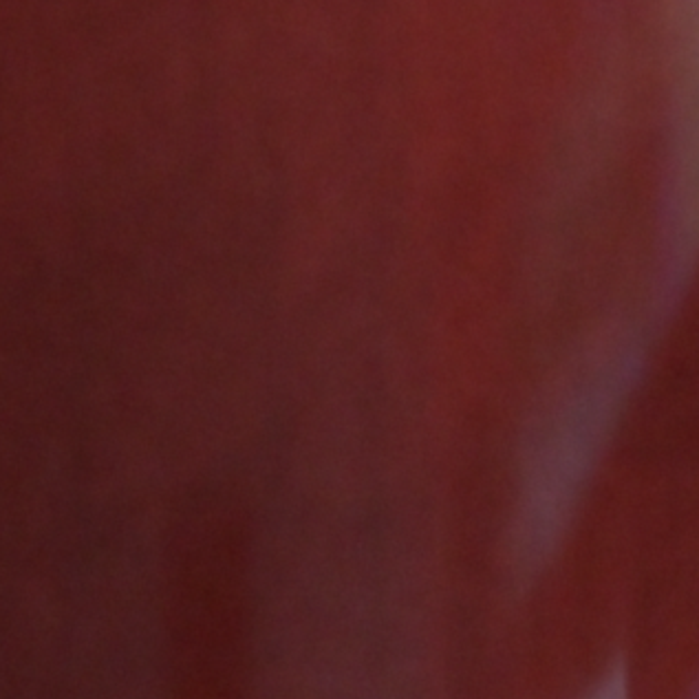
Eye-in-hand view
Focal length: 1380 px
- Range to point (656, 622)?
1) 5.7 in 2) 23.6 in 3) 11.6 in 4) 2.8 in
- 4) 2.8 in
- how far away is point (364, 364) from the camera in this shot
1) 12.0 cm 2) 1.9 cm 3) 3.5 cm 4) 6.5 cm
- 4) 6.5 cm
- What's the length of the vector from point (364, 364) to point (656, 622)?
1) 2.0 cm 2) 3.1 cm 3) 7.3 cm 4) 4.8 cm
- 1) 2.0 cm
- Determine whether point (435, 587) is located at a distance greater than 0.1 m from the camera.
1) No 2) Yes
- 1) No
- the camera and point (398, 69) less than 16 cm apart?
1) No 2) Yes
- 2) Yes
